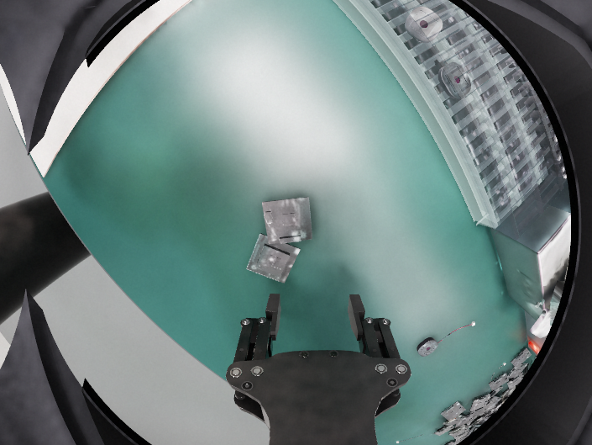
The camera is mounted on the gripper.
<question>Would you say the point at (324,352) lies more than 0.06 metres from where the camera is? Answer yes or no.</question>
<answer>yes</answer>
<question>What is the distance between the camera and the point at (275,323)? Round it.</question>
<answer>0.15 metres</answer>
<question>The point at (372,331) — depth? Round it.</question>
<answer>0.14 metres</answer>
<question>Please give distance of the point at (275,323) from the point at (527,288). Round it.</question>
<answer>0.26 metres</answer>
